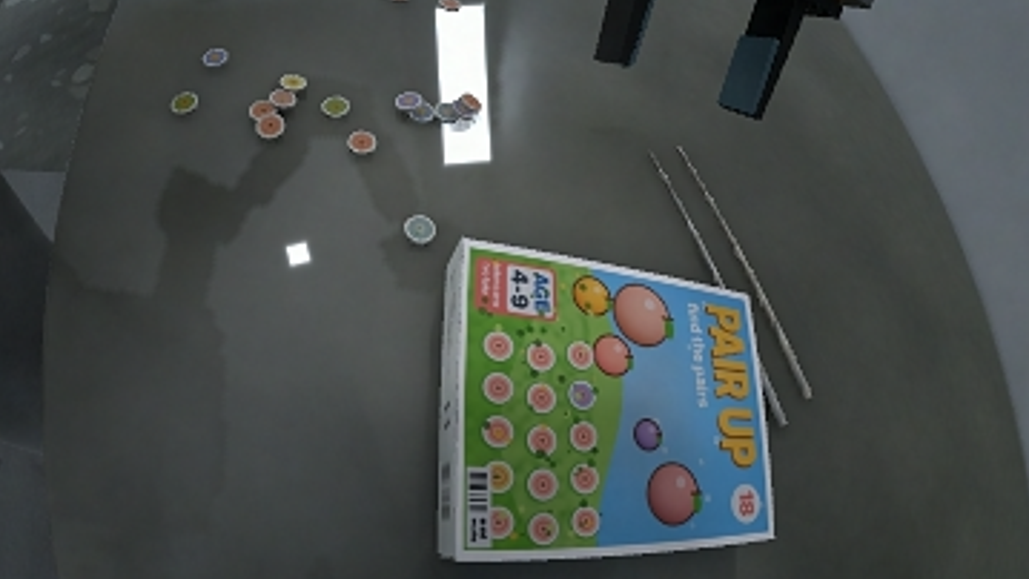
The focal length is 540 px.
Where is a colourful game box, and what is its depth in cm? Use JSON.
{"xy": [543, 428], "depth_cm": 24.7}
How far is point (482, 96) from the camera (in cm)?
33.9
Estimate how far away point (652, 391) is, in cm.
27.6
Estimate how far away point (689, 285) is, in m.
0.31
